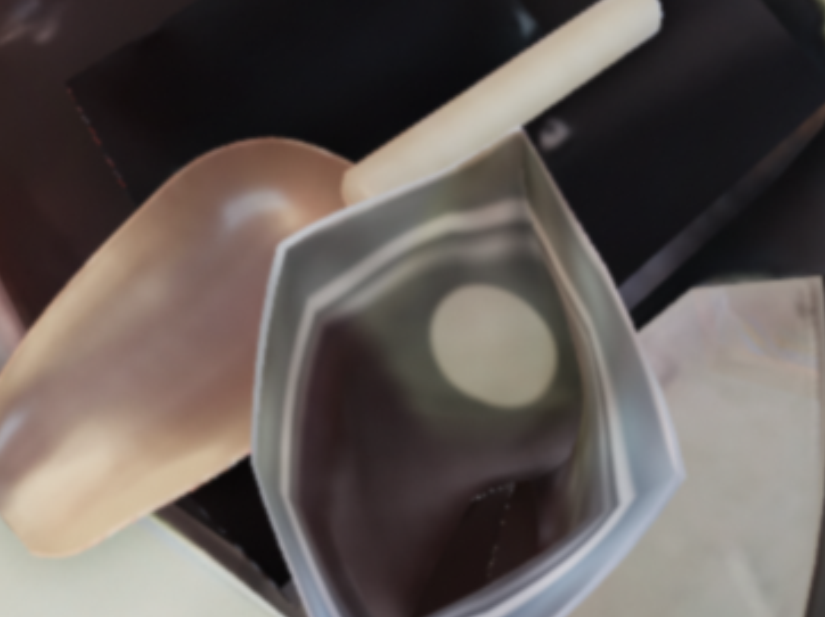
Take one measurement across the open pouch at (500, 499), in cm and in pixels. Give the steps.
Physical size ≈ 5.7 cm
Opposite edges: (287, 562), (678, 447)
Apparent size = √((678 − 287)² + (562 − 447)²) = 408 px
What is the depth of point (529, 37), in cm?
42.2
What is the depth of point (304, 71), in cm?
41.7
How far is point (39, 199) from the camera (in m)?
0.442
